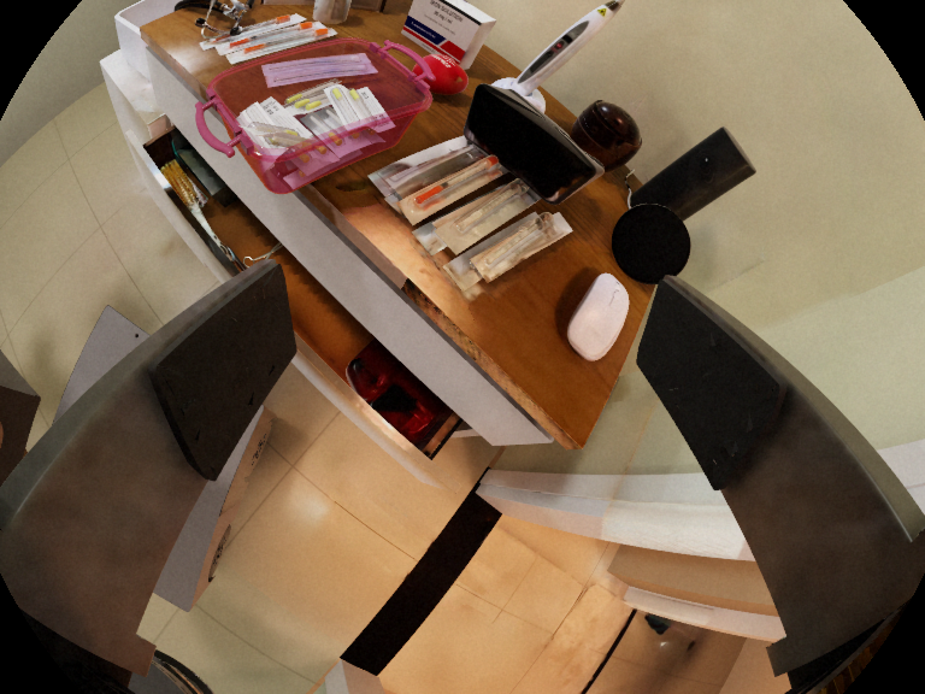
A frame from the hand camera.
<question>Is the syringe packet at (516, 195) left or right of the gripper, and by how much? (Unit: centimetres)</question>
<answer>right by 5.0 centimetres</answer>
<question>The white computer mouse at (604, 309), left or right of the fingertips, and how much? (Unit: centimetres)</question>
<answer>right by 13.9 centimetres</answer>
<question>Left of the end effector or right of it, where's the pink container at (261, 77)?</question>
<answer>left</answer>
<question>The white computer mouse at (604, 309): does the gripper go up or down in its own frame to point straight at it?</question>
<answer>down</answer>
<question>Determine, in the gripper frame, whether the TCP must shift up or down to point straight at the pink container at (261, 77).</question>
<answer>up</answer>
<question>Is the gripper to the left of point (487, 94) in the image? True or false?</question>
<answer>true</answer>
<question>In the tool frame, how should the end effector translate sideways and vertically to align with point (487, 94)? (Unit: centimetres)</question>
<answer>right by 2.2 centimetres / up by 10.3 centimetres</answer>
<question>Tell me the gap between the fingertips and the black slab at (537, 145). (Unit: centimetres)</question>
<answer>30.8 centimetres</answer>
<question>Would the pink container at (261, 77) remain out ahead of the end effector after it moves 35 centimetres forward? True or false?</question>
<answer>false</answer>
